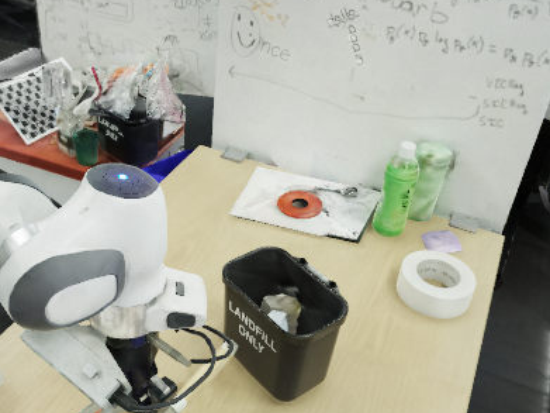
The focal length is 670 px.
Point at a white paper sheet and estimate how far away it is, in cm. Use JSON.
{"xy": [345, 213], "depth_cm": 145.2}
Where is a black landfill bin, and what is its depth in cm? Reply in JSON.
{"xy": [318, 299], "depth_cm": 104.6}
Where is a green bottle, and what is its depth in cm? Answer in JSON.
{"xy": [395, 172], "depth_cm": 131.3}
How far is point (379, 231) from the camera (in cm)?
139.8
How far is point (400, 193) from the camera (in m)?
1.332
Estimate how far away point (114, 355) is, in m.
0.727
